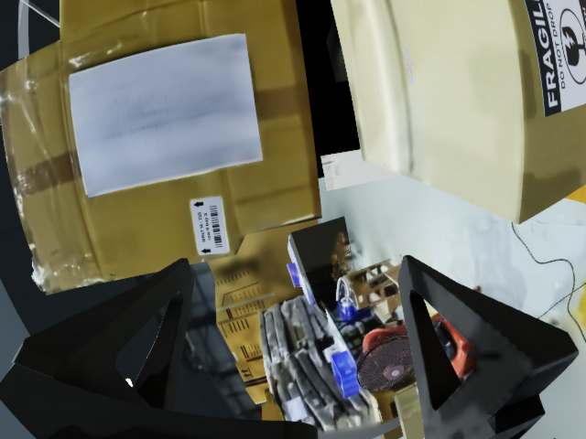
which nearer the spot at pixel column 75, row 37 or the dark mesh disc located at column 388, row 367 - the spot at pixel column 75, row 37
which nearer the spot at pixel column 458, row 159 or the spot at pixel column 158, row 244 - the spot at pixel column 458, row 159
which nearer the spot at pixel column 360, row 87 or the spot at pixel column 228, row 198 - the spot at pixel column 360, row 87
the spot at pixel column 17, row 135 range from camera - 335 millimetres
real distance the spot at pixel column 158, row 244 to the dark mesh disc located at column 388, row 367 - 1456 millimetres
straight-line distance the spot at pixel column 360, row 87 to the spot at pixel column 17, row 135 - 555 millimetres
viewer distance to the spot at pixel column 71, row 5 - 303 millimetres
